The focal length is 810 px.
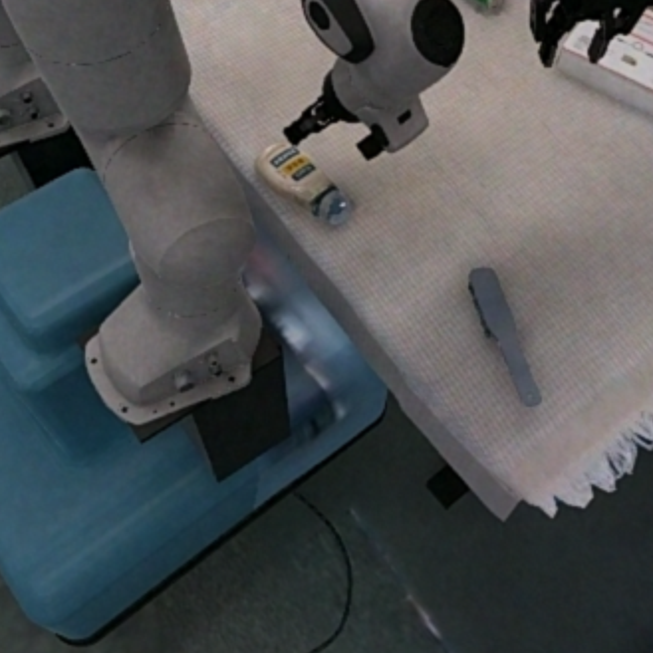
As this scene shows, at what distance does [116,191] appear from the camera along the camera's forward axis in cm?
72.5

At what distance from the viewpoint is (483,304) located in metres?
1.05

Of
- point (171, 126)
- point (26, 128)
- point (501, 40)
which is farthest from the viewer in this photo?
point (501, 40)

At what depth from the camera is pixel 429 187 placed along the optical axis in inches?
46.25

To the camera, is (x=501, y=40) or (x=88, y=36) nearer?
(x=88, y=36)

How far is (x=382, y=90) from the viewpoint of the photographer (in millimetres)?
876

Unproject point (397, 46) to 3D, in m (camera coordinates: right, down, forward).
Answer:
(0.072, -0.281, 0.804)

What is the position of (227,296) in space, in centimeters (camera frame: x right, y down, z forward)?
(-11.1, -3.4, 91.5)

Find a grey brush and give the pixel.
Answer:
(495, 302)

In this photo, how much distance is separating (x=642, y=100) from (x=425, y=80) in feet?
1.86

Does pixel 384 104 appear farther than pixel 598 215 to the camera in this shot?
No

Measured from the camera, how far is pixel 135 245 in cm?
72.4

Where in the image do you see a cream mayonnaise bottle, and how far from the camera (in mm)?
[298, 181], 1122 mm

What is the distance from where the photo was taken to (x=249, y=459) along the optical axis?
1.32 m

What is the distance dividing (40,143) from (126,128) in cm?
67.9

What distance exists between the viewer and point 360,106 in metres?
0.93

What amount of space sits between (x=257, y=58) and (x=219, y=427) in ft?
1.93

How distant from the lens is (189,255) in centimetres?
69.0

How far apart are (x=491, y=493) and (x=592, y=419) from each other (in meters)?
0.16
